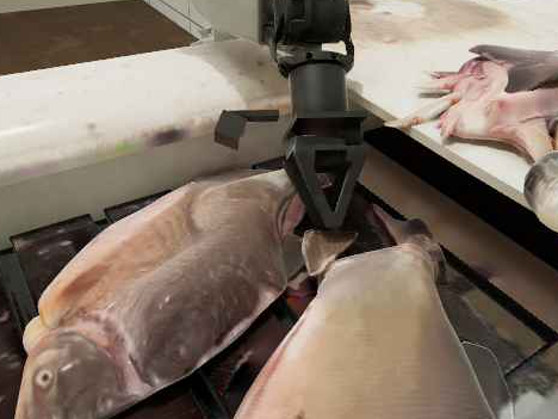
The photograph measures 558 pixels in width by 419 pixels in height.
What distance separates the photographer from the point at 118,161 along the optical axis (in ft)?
1.76

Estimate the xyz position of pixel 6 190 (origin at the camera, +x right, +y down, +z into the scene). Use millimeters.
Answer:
(-255, -18, 490)

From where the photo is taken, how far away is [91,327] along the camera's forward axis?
1.310ft

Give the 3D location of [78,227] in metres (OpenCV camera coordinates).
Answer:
(-0.203, 0.018, 0.526)

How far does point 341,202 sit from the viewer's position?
1.537ft

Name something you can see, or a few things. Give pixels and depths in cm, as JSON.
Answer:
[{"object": "fish strip", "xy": [529, 140], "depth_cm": 41.5}]

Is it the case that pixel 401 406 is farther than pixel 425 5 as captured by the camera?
No

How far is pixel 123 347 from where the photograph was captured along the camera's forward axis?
38.6cm

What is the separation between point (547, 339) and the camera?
0.44 metres

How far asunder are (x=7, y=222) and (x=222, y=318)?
0.25 meters

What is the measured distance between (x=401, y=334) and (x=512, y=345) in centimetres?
11.3

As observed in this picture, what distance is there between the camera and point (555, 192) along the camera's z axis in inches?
13.19

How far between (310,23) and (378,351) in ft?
1.01

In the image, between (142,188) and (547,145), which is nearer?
(547,145)

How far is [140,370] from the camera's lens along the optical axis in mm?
366

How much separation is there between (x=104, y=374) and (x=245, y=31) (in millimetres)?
366

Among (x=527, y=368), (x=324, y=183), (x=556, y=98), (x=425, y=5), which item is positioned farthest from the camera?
(x=425, y=5)

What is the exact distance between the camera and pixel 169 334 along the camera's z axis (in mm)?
369
